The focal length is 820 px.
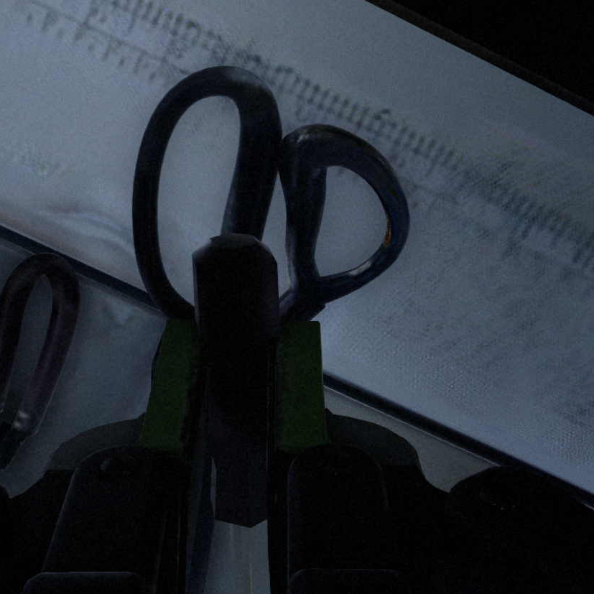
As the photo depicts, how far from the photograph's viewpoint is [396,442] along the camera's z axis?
114 mm

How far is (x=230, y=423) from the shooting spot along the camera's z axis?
0.457 feet

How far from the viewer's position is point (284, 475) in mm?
105

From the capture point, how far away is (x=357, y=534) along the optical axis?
0.296 feet

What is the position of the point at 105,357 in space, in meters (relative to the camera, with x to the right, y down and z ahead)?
(-0.071, 0.022, 0.302)

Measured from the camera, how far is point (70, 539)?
0.088 metres

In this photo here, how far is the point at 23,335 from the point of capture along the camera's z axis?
0.988 ft

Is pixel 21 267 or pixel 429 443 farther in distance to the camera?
pixel 429 443

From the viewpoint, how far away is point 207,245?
134mm

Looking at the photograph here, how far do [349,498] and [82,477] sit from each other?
0.105 feet

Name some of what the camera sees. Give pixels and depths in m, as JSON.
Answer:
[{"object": "black scissors", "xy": [248, 200], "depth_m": 0.259}]

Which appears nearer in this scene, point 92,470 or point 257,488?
point 92,470

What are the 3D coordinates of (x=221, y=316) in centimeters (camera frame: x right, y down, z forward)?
(-1.2, 0.3, 13.2)

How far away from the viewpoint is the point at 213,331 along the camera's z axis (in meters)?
0.134

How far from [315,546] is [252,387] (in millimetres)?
51

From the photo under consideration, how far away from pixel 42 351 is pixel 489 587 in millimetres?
230

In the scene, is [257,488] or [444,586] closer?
[444,586]

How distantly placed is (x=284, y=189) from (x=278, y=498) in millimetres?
168
